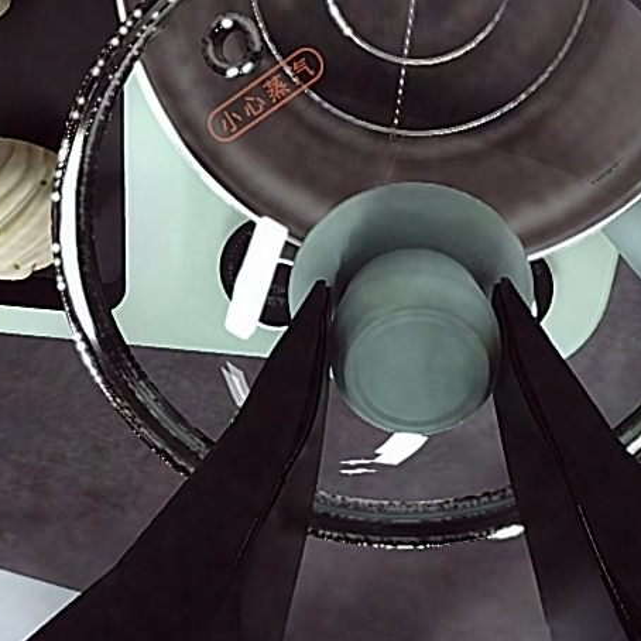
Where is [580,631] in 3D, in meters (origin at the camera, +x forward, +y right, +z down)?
(0.103, 0.035, 0.040)

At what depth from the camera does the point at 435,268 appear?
125mm

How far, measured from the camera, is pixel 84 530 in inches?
17.92

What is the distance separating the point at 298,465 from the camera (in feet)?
0.357

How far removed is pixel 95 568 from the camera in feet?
1.539

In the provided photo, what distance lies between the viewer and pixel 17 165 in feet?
0.880

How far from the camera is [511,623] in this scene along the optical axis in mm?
468

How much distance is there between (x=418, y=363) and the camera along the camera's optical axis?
124 millimetres

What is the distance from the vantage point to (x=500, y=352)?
12.5cm

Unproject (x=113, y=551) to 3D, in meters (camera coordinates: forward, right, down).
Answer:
(0.462, -0.115, 0.126)

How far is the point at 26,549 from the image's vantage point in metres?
0.466
